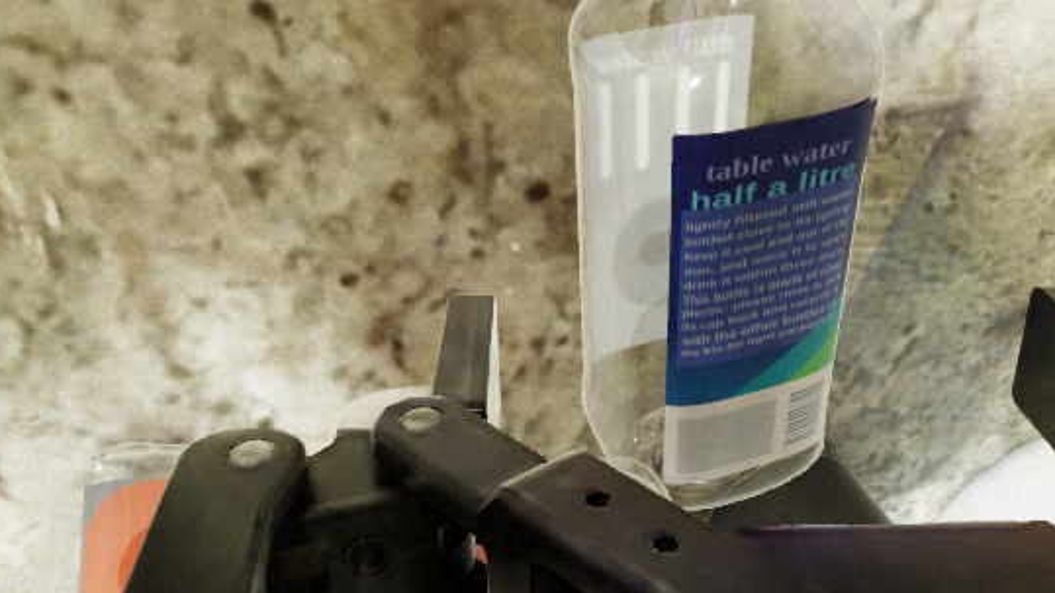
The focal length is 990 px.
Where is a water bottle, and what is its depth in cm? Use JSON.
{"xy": [760, 167], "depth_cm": 20.7}
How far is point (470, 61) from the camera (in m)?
0.238
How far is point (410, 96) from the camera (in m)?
0.238
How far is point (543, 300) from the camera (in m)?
0.285
